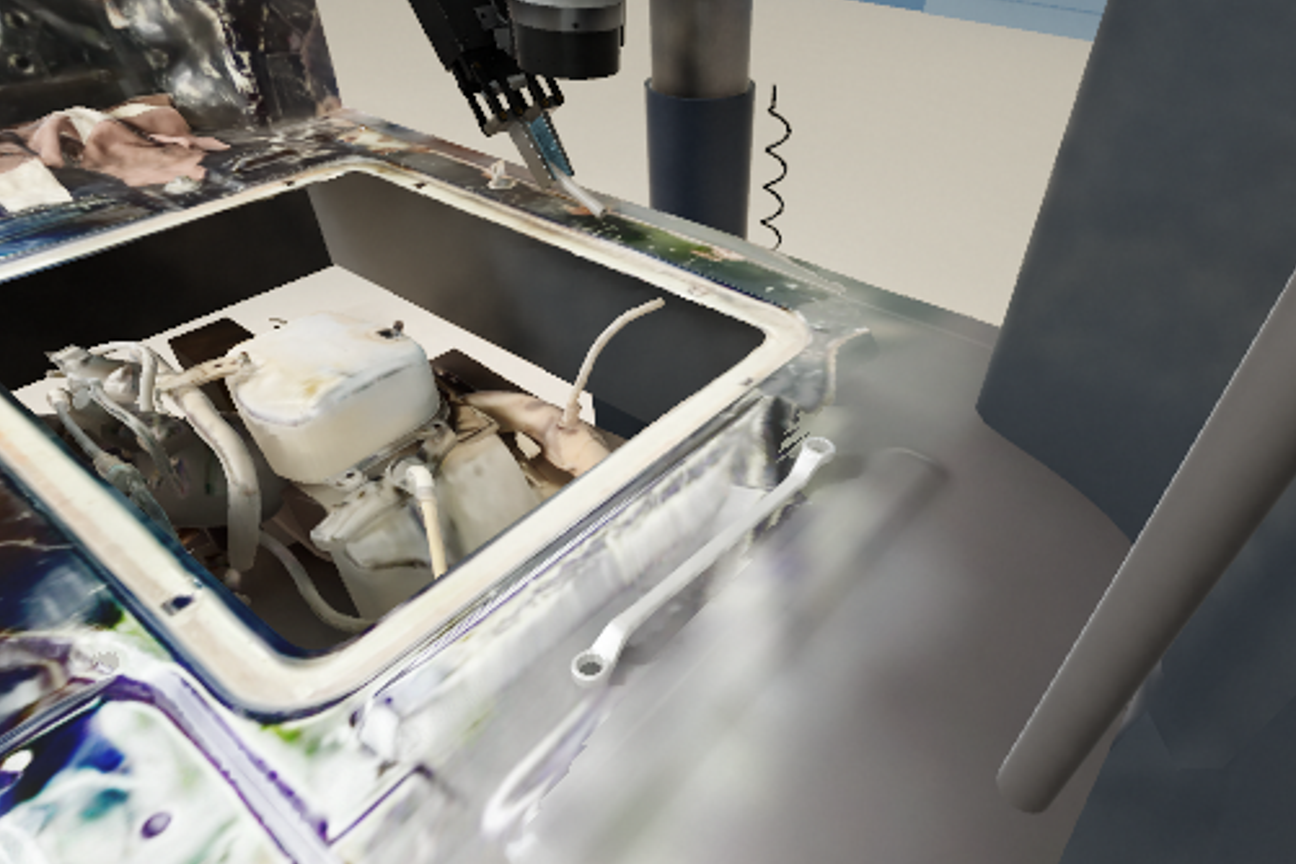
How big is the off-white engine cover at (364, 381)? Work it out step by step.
Real size ≈ 16.6 cm
Edges: (253, 438), (426, 351)
Apparent size = √((426 - 253)² + (438 - 351)²) = 194 px
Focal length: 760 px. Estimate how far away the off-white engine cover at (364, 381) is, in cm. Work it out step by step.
Distance = focal length · real size / apparent size = 760 · 16.6 / 194 = 65.0 cm
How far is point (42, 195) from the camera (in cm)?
78.9
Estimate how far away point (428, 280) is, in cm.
112.4
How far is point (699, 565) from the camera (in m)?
0.415
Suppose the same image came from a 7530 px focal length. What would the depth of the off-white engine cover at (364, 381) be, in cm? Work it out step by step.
Distance = focal length · real size / apparent size = 7530 · 16.6 / 194 = 644.3 cm
